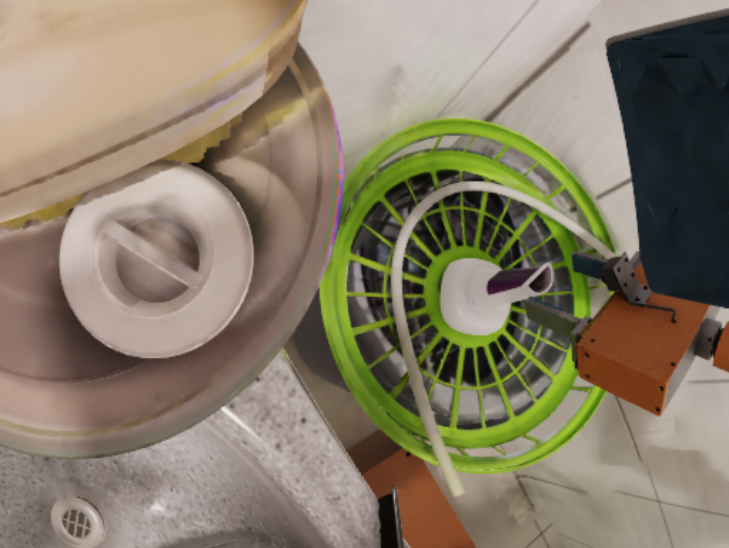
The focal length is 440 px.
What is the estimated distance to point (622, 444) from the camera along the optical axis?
30.74 inches

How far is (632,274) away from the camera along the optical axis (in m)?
0.348

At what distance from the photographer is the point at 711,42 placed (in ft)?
0.067

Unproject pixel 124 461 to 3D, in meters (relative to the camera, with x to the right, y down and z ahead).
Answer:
(-0.214, 0.173, 0.333)

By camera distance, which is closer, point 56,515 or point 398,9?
point 398,9

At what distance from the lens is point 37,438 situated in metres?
0.070

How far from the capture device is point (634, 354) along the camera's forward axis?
0.300 m

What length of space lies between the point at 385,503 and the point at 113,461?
10.36 inches

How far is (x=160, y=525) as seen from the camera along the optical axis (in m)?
0.338

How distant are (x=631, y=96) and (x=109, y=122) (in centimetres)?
5.7

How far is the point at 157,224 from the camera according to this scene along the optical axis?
75mm

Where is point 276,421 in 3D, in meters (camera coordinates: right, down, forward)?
(-0.047, 0.080, 0.225)

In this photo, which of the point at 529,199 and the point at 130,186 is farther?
the point at 529,199

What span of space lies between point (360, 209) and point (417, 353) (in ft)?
0.969

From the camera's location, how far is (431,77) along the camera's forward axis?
16.33 inches

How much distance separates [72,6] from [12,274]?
0.197 ft
